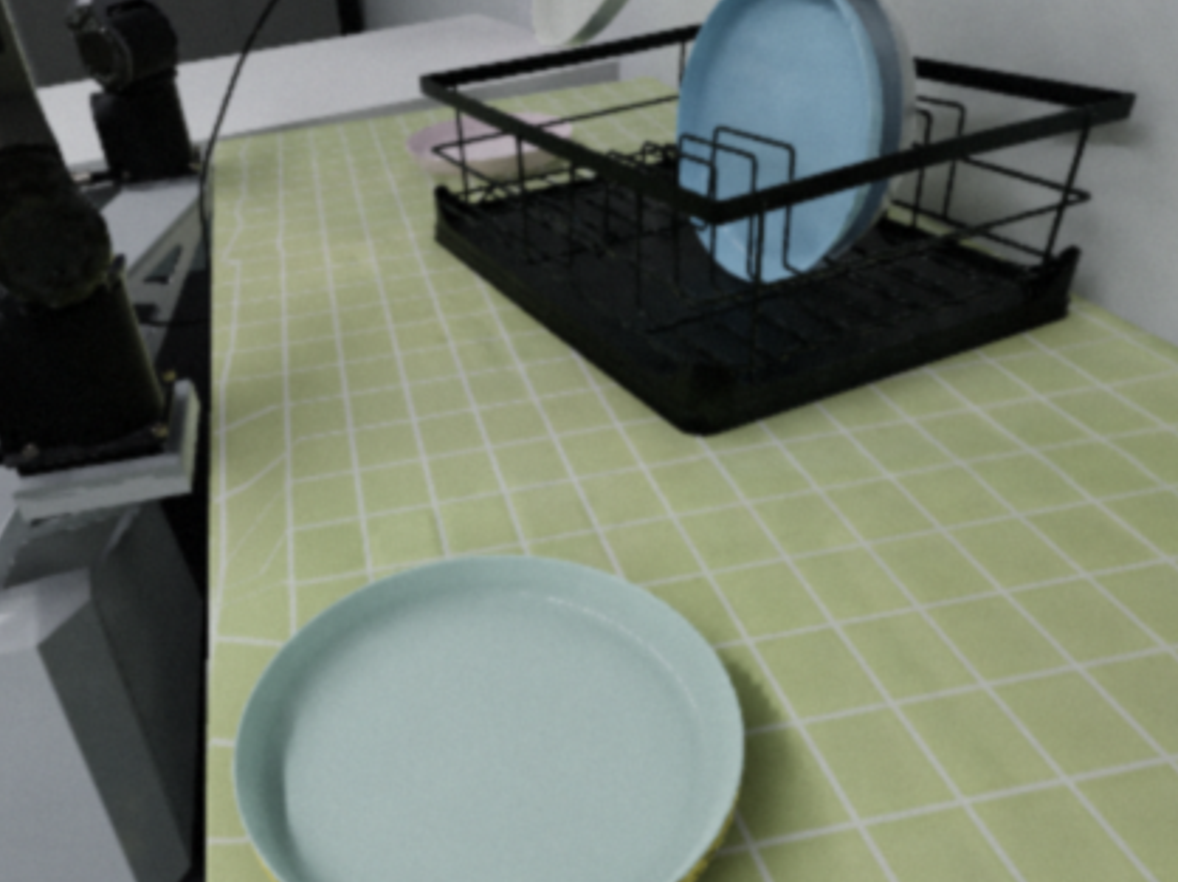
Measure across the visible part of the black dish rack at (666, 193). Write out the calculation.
Physical size ≈ 47.0 cm
Opposite edges: (445, 160), (1053, 255)
Size in the image = √((1053 − 445)² + (255 − 160)²) = 615 px
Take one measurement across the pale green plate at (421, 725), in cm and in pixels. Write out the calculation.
Physical size ≈ 18.3 cm
Opposite edges: (234, 759), (743, 759)
Size in the image = 743 − 234 = 509 px
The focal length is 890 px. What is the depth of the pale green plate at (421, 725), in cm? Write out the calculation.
Depth = focal length × physical size / size in the image = 890 × 18.3 / 509 = 32.0 cm
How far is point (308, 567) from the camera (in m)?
0.452
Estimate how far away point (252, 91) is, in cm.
137.4
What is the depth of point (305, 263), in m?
0.783
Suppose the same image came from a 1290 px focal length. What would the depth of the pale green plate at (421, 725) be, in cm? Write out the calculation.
Depth = focal length × physical size / size in the image = 1290 × 18.3 / 509 = 46.4 cm
